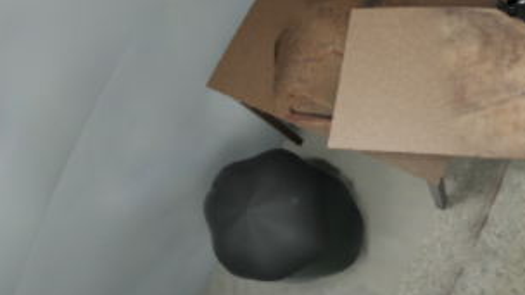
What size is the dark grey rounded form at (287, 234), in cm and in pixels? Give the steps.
Real size ~ 46.3 cm
Endpoints: (265, 150), (300, 282)
Size in the image = sqrt((300 - 265)**2 + (282 - 150)**2) = 137 px
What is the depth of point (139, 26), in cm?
102.5
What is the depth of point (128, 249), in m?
1.27
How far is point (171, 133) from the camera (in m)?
1.27
